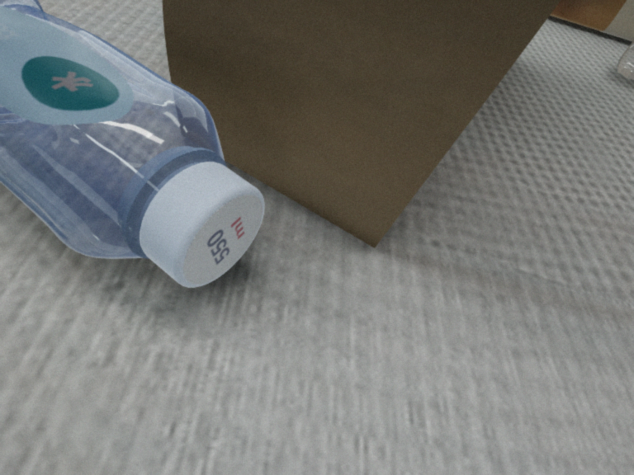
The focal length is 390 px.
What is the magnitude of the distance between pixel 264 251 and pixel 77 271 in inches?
2.46

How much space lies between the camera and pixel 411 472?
10.8 centimetres

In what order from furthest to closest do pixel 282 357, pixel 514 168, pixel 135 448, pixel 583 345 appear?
pixel 514 168 > pixel 583 345 > pixel 282 357 > pixel 135 448

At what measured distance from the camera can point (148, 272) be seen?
0.133 metres

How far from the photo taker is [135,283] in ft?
0.426

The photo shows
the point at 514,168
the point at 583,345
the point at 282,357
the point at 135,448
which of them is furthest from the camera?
the point at 514,168

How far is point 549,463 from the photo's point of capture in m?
0.116

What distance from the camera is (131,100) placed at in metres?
0.101

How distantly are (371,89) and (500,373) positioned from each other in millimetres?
104

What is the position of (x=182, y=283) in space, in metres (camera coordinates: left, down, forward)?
(0.037, 0.013, 0.107)

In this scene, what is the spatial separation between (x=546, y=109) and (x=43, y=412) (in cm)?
32.1

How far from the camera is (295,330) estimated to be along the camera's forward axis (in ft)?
0.425

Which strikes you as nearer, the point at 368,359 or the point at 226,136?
the point at 368,359

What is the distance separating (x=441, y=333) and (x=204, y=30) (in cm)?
13.7

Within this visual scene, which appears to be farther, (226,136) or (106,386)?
(226,136)

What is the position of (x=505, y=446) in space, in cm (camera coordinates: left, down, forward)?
(-5.7, 6.3, 11.7)

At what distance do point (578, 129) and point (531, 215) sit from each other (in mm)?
118

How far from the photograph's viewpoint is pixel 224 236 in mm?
110

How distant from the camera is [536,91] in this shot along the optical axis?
11.47 inches

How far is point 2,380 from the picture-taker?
0.342 feet

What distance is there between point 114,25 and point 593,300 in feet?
0.977

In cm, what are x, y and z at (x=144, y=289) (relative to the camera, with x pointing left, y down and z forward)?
(5.7, 1.7, 12.9)

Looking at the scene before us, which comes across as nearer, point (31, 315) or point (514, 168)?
point (31, 315)
